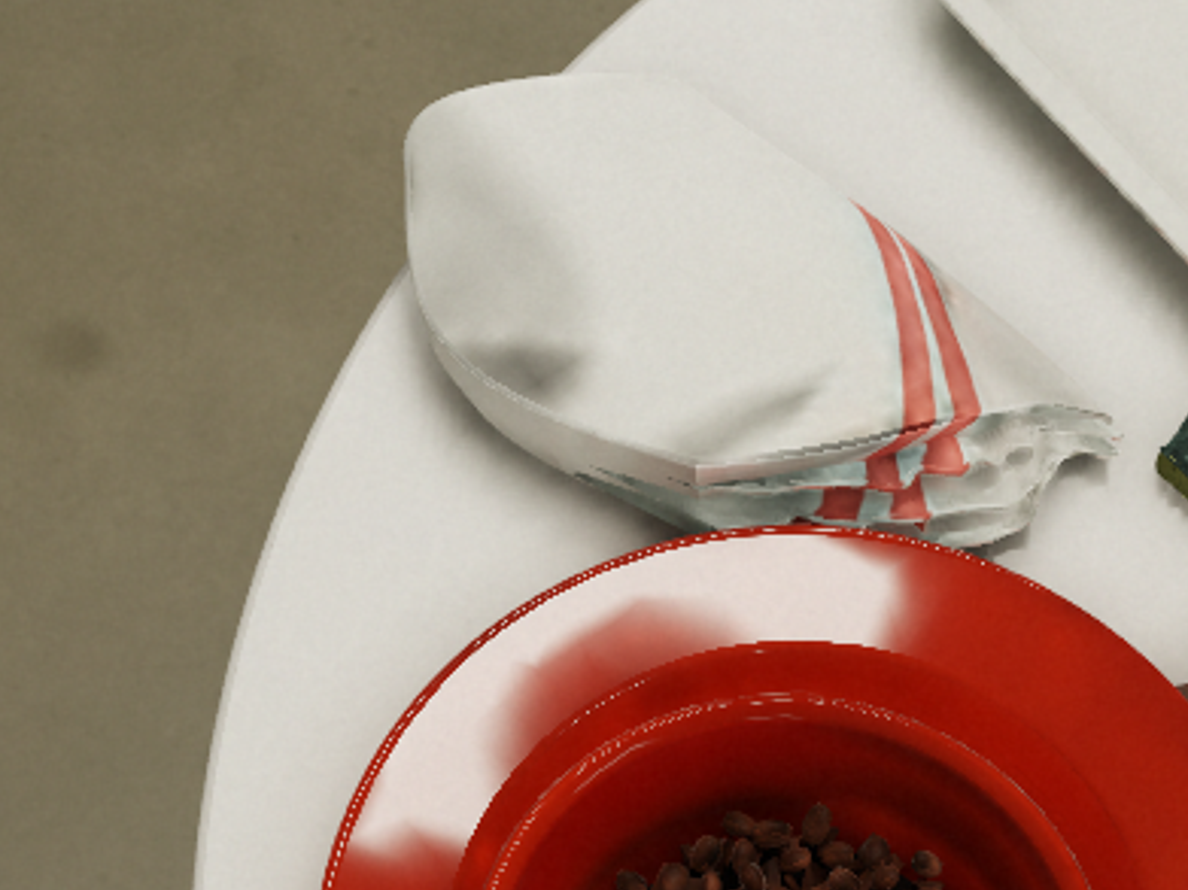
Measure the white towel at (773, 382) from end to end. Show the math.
Actual size ~ 21.9 cm
Edge pixels: (410, 130), (996, 538)
Size in pixels = sqrt((996 - 410)**2 + (538 - 130)**2) = 714 px
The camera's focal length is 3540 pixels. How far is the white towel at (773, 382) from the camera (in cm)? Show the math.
Depth = focal length * actual size / size in pixels = 3540 * 21.9 / 714 = 108.6 cm
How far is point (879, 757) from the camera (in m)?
0.936
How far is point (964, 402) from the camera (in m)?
1.011
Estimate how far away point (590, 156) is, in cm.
105.8
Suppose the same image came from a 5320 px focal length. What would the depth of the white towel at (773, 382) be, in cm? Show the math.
Depth = focal length * actual size / size in pixels = 5320 * 21.9 / 714 = 163.2 cm
